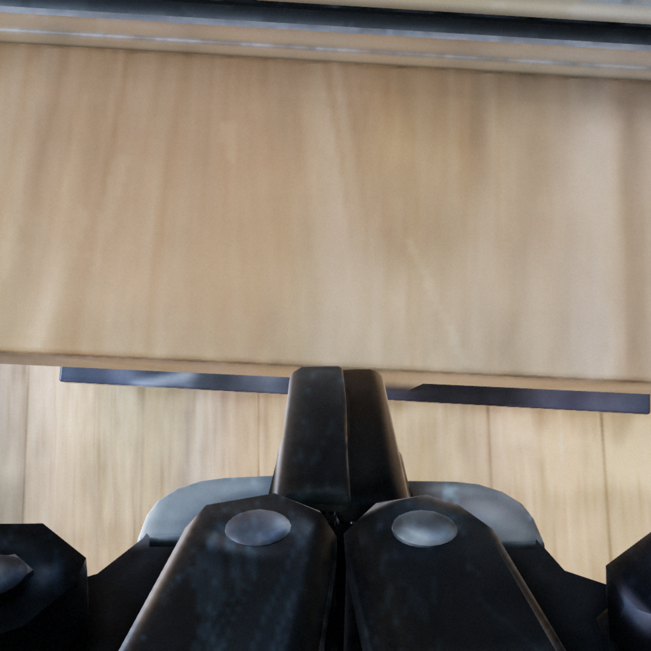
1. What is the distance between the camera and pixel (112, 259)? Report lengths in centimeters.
16.5 centimeters
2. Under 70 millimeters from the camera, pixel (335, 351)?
no
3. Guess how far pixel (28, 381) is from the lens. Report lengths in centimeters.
92.2 centimeters
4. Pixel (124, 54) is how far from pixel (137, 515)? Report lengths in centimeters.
80.1 centimeters
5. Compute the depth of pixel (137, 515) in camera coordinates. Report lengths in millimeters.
902 millimeters
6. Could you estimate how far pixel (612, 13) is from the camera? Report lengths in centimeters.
14.8 centimeters
